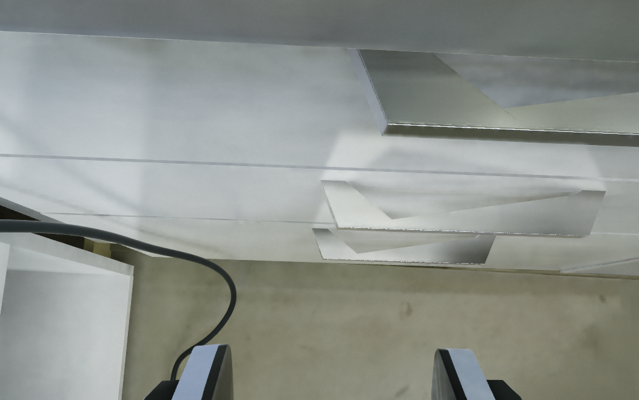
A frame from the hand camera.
(1) How much left-right adjustment before the fingers are lined up with the surface at 311,122? (Unit: mm)
Solution: left 6
(2) Gripper needs to go left or right to reach the surface at 564,226?
Solution: right
(3) My fingers vs the surface at 566,9: how far apart, left to right? (Unit: mm)
Solution: right 43
